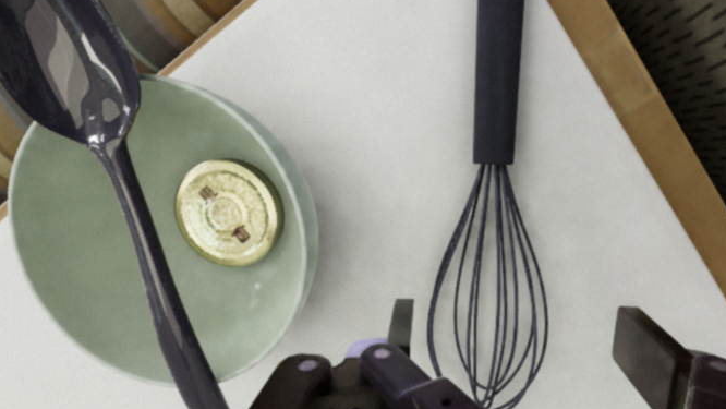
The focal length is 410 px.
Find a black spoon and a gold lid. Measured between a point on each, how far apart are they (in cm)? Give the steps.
Black spoon: at (68, 96), depth ≈ 17.4 cm
Gold lid: at (242, 199), depth ≈ 24.5 cm
Offset across the image ≈ 5.9 cm
Depth offset = 24.5 − 17.4 = 7.1 cm
Distance = √(offset across the image² + depth offset²) = √(5.9² + 7.1²) = 9.2 cm
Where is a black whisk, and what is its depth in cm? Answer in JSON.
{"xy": [506, 27], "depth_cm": 19.8}
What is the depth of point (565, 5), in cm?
25.3
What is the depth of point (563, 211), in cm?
23.7
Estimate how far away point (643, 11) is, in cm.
30.8
